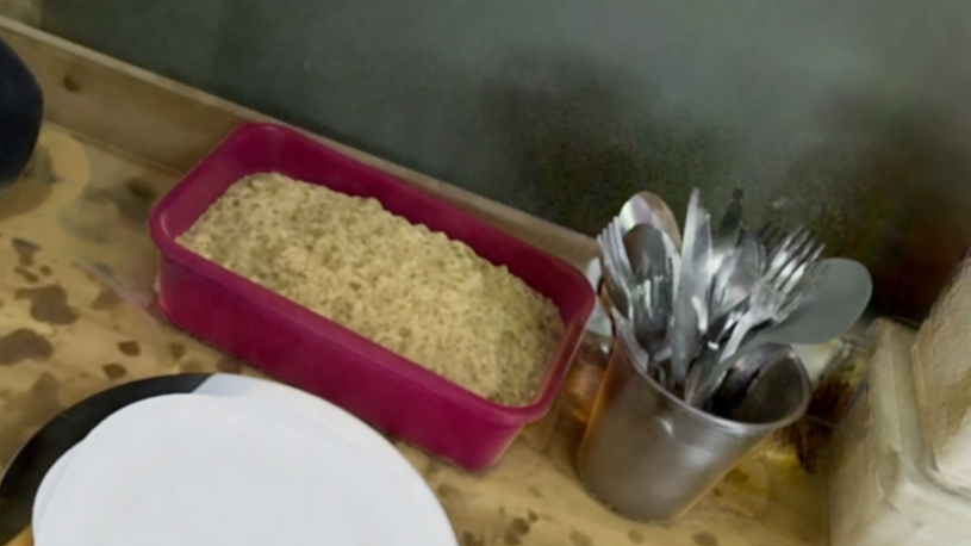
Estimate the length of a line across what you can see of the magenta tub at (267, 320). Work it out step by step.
Real size ≈ 28.5 cm
Opposite edges: (167, 192), (558, 387)
Apparent size = √((558 - 167)² + (387 - 192)²) = 437 px
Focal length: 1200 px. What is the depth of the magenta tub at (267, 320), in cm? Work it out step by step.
Distance = focal length × real size / apparent size = 1200 × 28.5 / 437 = 78.3 cm
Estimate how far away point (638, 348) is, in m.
0.800
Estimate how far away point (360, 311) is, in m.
0.773
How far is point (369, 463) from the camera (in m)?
0.721
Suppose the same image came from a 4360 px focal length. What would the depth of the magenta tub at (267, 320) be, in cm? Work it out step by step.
Distance = focal length × real size / apparent size = 4360 × 28.5 / 437 = 284.3 cm
